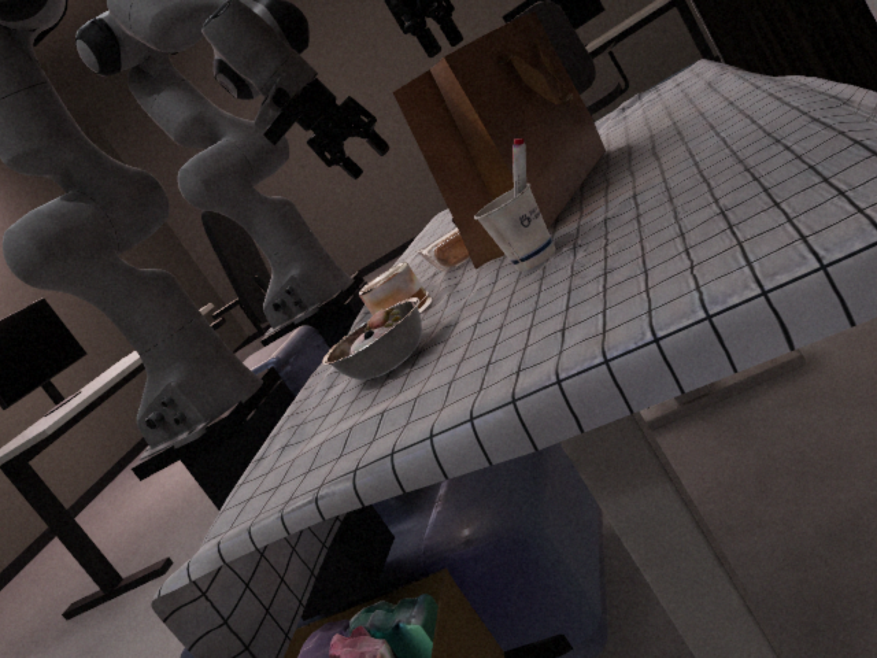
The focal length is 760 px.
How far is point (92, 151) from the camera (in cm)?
107.0
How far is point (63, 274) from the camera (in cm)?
103.4
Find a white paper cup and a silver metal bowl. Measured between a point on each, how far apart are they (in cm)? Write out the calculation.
White paper cup: at (517, 228), depth: about 88.2 cm
Silver metal bowl: at (392, 346), depth: about 83.3 cm
Difference in the image plane: about 19.7 cm
Depth difference = 88.2 - 83.3 = 4.9 cm
Total distance = sqrt(difference in the image plane^2 + depth difference^2) = sqrt(19.7^2 + 4.9^2) = 20.3 cm
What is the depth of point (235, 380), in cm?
113.0
